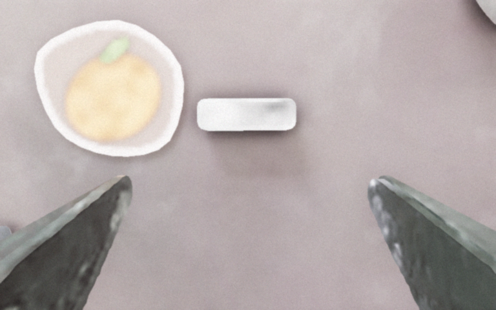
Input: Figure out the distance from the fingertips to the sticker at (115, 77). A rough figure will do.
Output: roughly 9cm
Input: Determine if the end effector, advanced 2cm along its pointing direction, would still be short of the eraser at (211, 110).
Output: yes
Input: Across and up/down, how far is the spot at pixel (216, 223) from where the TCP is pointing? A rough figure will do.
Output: left 1cm, down 5cm
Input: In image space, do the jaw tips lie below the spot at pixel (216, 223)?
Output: no
